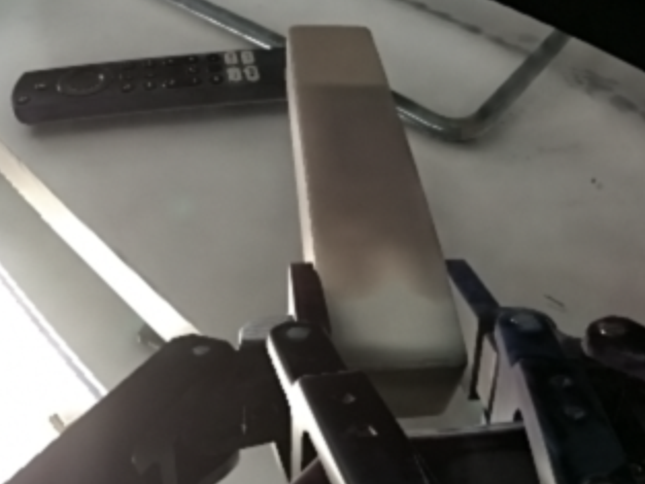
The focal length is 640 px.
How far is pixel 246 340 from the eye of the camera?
132 millimetres

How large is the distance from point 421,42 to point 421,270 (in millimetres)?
263

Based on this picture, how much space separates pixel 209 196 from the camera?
273mm

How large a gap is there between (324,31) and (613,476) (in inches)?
8.13

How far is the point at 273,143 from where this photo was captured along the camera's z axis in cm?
30.2

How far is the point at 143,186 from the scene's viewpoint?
274 mm

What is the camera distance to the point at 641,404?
12.2 cm

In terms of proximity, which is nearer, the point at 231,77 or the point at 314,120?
the point at 314,120

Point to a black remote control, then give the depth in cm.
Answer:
(213, 79), 30.6 cm

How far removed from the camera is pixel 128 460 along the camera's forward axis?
0.085 metres

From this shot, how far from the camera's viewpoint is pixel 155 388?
103 mm

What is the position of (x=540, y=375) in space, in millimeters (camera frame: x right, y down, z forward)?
(36, 22, 100)

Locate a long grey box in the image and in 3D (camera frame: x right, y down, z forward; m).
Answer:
(394,252), at (0.018, 0.003, 0.164)

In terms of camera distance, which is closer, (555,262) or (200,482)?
(200,482)

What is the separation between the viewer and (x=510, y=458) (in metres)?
0.091

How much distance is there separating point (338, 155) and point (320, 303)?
62 millimetres

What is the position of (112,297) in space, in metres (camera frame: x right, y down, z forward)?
(-0.162, 0.044, 0.480)

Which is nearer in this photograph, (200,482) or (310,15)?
(200,482)

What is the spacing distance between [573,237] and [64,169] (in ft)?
0.761
